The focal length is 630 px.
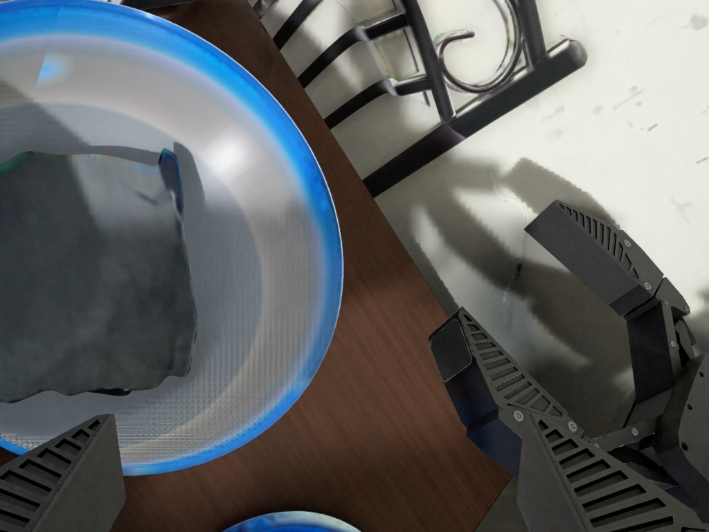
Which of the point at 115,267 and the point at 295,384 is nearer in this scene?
the point at 295,384

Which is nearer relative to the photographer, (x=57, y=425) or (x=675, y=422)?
(x=675, y=422)

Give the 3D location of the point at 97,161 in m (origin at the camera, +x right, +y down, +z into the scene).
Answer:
(-0.120, -0.049, 0.297)

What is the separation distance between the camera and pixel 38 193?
29.1 cm

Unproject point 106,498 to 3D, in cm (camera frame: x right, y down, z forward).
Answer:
(-6.3, 5.9, 16.0)

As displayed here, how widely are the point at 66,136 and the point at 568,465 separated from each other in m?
0.270

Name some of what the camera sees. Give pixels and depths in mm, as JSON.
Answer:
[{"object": "black metal chair", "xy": [527, 16], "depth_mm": 407}]

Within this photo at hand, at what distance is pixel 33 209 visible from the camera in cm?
29.0

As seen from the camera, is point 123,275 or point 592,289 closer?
point 123,275

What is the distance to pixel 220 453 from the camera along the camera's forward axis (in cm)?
22.0

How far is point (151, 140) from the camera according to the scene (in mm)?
314

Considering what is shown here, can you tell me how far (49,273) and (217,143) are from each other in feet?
0.323

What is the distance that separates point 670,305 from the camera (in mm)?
347

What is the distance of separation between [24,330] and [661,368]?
308 mm

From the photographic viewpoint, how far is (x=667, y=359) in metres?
0.324

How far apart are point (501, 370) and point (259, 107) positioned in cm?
15.7

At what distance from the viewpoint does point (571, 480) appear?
142 mm

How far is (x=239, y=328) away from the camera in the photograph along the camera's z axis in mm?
315
